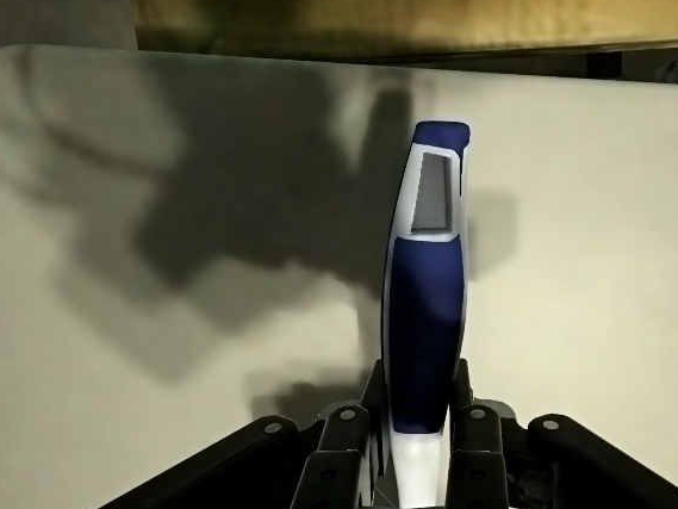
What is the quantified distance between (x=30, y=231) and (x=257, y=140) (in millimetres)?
126

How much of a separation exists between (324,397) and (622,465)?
0.597 ft

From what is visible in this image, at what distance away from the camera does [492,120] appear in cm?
21.3

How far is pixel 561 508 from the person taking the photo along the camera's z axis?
0.342 ft

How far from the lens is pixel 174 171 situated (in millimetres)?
254

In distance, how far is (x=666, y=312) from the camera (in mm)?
206

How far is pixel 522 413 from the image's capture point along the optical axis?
0.232 metres

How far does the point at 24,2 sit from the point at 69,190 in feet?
3.976

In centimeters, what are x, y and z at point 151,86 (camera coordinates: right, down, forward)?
(-8.3, -8.3, 24.9)

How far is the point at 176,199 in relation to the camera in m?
0.256

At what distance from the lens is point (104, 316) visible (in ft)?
0.902

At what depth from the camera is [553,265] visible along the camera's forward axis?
0.216 meters

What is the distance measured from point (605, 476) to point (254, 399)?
0.670 ft

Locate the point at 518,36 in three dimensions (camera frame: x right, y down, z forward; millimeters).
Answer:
(147, -172, 323)

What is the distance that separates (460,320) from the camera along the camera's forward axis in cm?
13.8

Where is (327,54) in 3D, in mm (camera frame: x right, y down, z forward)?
(1, -157, 359)

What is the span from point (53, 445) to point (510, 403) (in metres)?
0.249
